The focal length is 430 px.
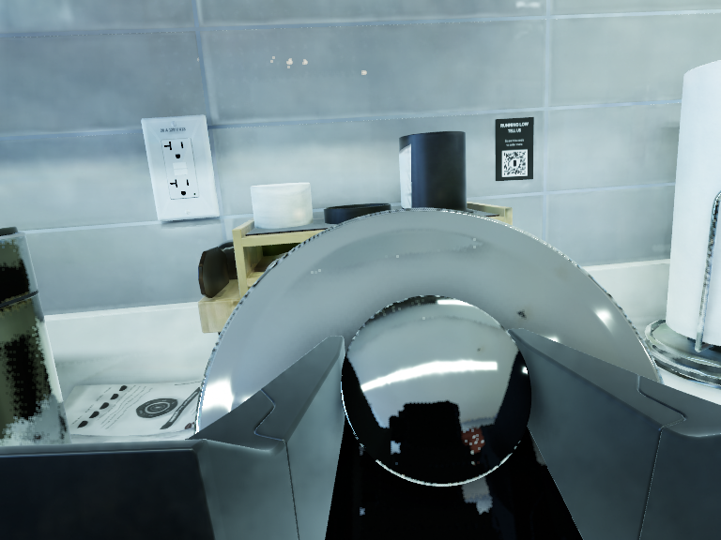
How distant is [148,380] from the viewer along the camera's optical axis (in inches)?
20.22

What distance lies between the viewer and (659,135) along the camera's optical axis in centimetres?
54.8

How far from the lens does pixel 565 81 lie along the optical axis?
522 millimetres

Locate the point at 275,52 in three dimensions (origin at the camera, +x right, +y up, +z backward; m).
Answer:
(-0.096, 0.245, -0.480)

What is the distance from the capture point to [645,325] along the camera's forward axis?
57.4cm

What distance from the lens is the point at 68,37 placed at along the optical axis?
17.92 inches

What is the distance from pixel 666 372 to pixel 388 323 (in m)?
0.52

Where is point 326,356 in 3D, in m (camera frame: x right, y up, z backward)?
(-0.007, -0.019, -0.092)

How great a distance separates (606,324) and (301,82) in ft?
1.50

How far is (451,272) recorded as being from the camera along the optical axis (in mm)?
129

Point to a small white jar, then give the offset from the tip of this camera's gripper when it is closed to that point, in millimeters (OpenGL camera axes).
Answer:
[292, 204], offset (-83, 87, -313)

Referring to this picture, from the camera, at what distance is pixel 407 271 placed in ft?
0.43

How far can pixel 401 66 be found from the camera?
0.50 metres

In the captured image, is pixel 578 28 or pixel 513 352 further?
pixel 578 28

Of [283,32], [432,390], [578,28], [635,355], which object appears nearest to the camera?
[432,390]

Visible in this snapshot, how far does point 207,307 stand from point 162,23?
321 mm

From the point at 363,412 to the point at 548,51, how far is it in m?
0.56

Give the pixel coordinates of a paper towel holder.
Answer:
(653, 337)

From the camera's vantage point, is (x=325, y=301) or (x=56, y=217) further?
(x=56, y=217)
